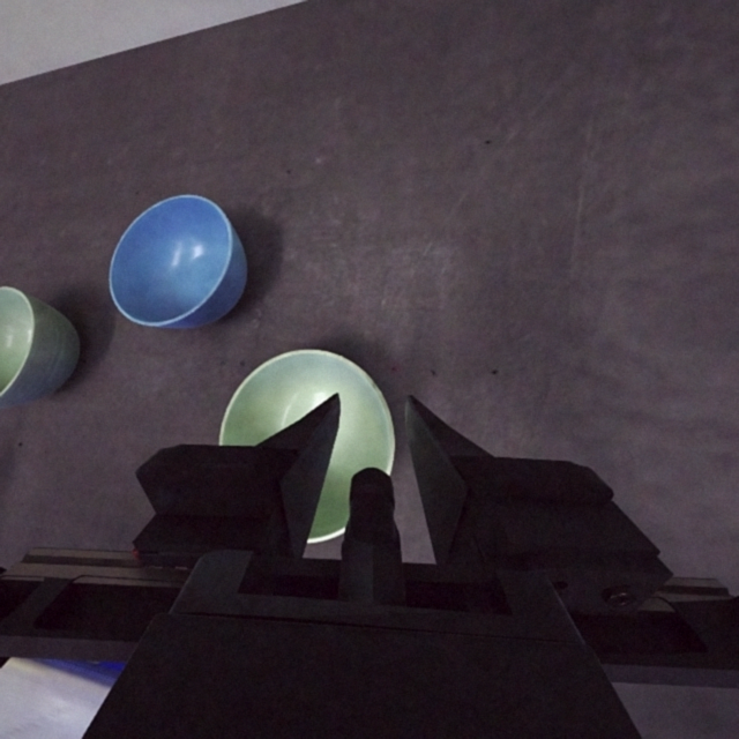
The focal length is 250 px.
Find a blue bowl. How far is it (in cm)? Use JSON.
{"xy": [198, 288], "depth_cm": 28.5}
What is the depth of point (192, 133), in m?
0.338
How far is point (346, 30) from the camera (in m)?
0.321
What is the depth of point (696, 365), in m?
0.190
